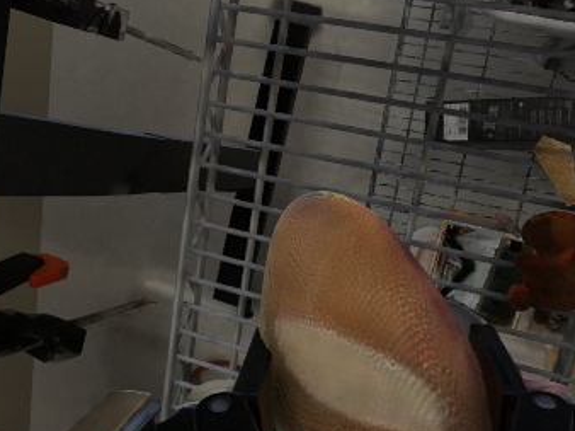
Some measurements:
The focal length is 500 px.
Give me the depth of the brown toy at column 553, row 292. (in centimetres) 25.0cm
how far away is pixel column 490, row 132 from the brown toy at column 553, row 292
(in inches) 20.0in
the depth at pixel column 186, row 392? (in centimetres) 39.8cm
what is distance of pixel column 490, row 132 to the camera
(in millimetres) 707mm
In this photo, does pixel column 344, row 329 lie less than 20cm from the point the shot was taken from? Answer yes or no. yes
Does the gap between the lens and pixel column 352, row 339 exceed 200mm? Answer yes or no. no
